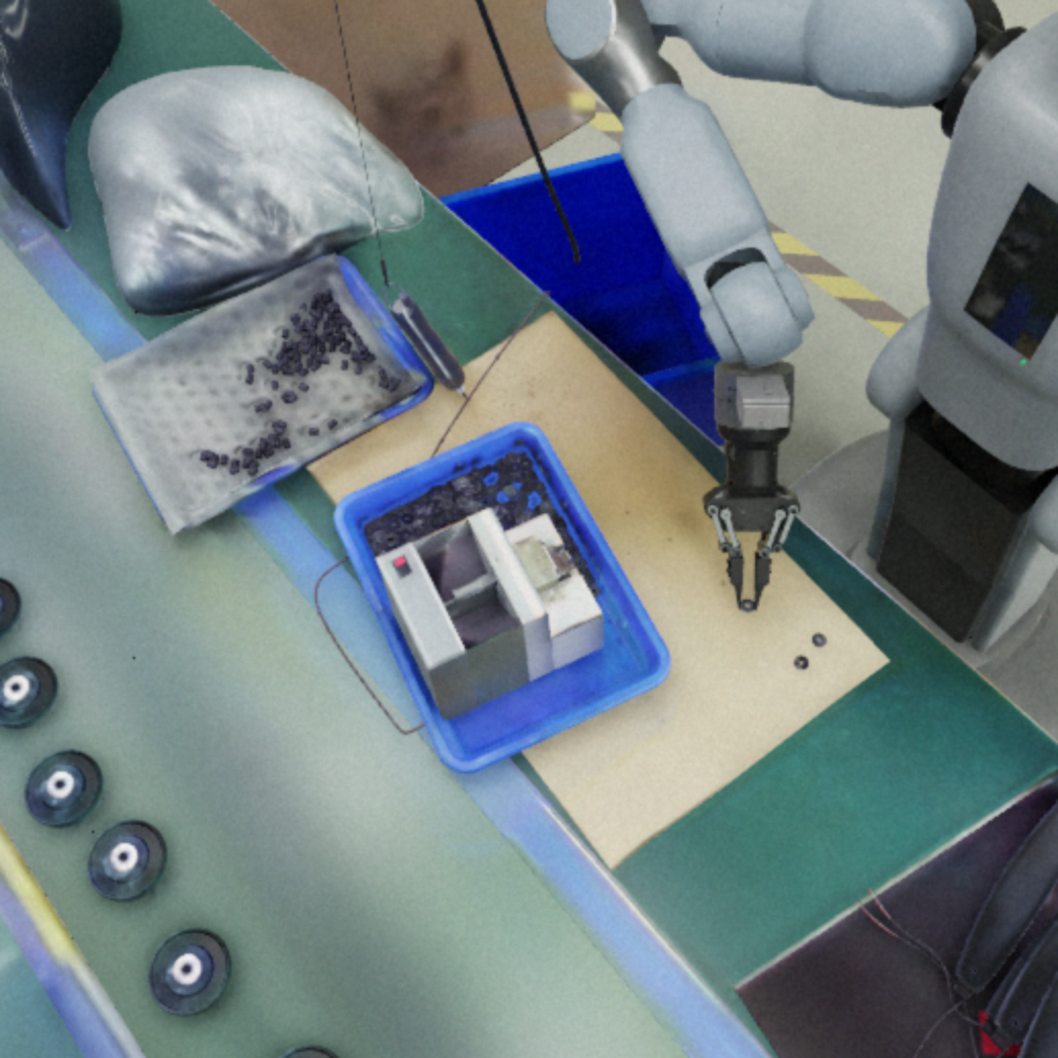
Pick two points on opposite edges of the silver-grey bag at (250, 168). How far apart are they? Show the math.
True size ≈ 34.6 cm
Opposite edges: (104, 217), (365, 130)
Size in pixels = √((365 − 104)² + (217 − 130)²) = 275 px
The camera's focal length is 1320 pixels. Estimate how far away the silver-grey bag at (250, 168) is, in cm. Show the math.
Depth = focal length × true size ÷ size in pixels = 1320 × 34.6 ÷ 275 = 166.1 cm
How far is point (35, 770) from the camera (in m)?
1.303
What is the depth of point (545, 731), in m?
1.274
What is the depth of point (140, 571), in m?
1.424
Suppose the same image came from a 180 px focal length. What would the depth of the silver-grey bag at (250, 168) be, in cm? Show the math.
Depth = focal length × true size ÷ size in pixels = 180 × 34.6 ÷ 275 = 22.6 cm
